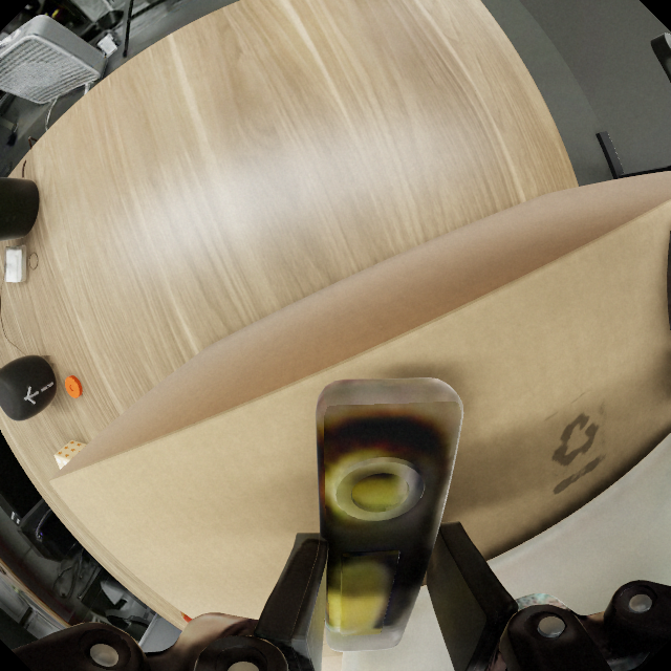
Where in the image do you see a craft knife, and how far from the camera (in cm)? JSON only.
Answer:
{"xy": [387, 552], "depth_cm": 5.5}

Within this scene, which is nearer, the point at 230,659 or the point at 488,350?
the point at 230,659

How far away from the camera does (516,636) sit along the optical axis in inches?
0.89

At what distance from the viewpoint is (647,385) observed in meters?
0.088

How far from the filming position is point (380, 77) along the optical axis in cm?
27.4

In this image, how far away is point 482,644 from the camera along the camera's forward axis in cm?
3.0

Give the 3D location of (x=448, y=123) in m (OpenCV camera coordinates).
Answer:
(0.132, -0.248, 0.289)

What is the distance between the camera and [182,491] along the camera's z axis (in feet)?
0.318

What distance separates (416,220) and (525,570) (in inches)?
12.74

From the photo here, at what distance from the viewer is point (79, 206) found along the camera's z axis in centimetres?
30.3

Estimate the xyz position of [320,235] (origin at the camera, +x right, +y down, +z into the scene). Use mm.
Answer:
(-16, -108, 323)

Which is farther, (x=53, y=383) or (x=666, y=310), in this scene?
(x=53, y=383)

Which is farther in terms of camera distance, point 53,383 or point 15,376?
point 53,383

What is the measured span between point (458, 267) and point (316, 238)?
21.9cm

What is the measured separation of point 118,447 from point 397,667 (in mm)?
141

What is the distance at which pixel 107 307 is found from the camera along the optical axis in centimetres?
33.9

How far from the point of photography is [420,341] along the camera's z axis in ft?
0.277

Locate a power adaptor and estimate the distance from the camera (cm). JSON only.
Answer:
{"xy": [13, 275], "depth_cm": 29.8}

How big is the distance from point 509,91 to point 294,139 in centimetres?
29.0
